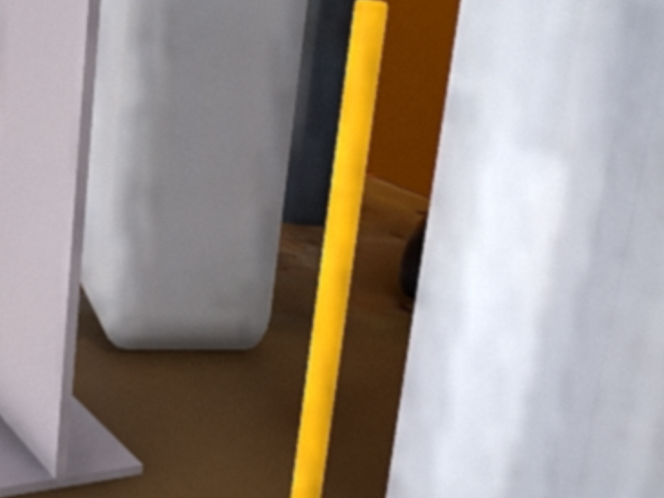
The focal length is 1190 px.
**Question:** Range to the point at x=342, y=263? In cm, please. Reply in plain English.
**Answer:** 22cm.

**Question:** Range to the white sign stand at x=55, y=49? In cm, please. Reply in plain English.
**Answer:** 30cm.

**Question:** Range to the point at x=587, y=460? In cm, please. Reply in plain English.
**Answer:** 14cm.

